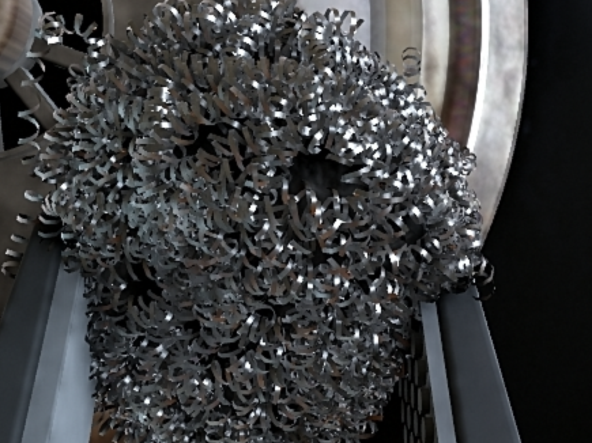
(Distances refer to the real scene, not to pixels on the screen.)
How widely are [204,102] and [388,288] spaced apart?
0.102ft

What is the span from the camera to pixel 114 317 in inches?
5.10

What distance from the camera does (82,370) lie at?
0.125 m

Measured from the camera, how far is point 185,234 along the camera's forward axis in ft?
0.373

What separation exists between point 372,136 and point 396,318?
0.077ft

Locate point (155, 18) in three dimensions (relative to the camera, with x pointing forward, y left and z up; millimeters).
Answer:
(116, 17, 25)

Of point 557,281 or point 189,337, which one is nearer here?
point 189,337

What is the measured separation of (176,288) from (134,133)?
0.021 meters

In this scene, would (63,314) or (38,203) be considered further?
(38,203)

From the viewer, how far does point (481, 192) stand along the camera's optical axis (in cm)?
19.0

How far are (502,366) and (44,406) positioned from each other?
0.113 meters

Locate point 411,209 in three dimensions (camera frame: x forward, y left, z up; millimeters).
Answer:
(112, -13, 1)

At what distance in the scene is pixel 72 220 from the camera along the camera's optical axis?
0.122m

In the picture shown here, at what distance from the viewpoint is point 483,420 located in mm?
109

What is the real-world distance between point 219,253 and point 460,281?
31 millimetres

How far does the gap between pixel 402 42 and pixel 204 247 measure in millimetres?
90

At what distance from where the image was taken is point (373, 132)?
0.113 meters

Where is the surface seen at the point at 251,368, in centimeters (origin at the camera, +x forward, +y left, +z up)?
(12.6, 0.6, -1.9)

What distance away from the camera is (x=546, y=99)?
0.195 metres

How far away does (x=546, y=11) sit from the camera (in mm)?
194

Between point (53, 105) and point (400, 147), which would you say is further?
point (53, 105)
